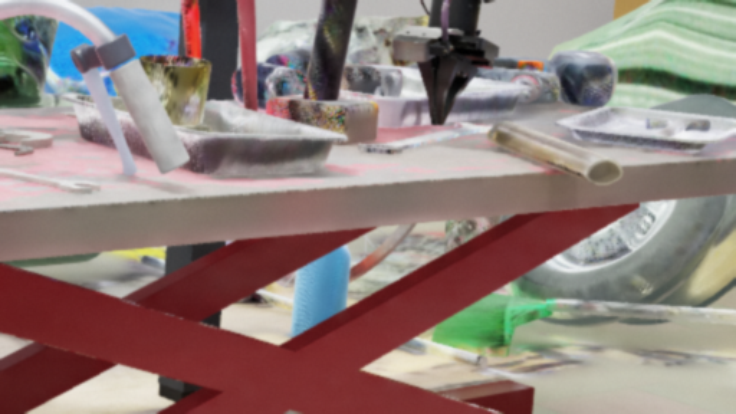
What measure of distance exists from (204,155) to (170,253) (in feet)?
2.647

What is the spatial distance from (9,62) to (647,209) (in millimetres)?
1035

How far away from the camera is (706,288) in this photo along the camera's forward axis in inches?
141.13

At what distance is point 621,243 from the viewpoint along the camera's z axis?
3643mm

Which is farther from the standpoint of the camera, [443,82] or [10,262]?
[10,262]

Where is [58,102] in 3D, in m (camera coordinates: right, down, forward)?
(-0.495, -0.167, 3.649)

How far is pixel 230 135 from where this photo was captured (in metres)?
2.218

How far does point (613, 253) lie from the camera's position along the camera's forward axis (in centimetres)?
364.9

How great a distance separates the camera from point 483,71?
3.069m

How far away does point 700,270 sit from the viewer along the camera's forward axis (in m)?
3.581

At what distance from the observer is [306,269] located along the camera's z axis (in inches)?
136.18

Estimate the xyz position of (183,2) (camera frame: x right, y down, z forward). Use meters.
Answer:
(-0.209, -0.232, 2.589)

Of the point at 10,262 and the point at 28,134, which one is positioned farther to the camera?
the point at 10,262

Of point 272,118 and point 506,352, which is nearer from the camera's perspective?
point 272,118

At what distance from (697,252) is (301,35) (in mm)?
854

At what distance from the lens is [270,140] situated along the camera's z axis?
7.429ft
